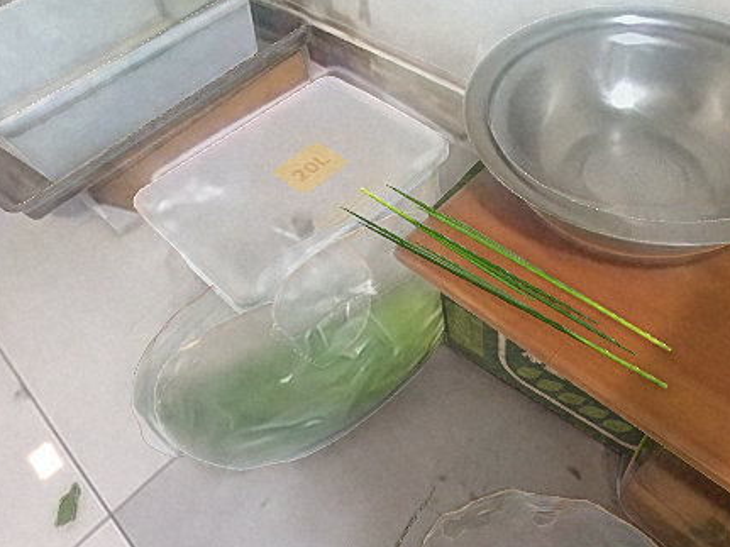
What is the distance between the camera and the green chive stalks located at (481, 263)?
=> The range from the camera to the green chive stalks located at (481, 263) is 51.3 cm.
Could you work out the distance between the shallow rectangular tray located at (31, 187) and the green chive stalks located at (481, 263)?
=> The distance separating the shallow rectangular tray located at (31, 187) and the green chive stalks located at (481, 263) is roughly 80.7 cm.
How far does the steel bowl located at (593, 112) lie from the point of view of this shot?
=> Along the camera's viewing axis, the steel bowl located at (593, 112) is 60.9 cm out.
Find out if the pale blue tub located at (41, 107) is farther than 120 cm from the camera
(Y/N)
=> N
For this image, is the camera closer to the spot at (214, 353) or not, when compared with the spot at (110, 5)? (Y/N)
=> Y
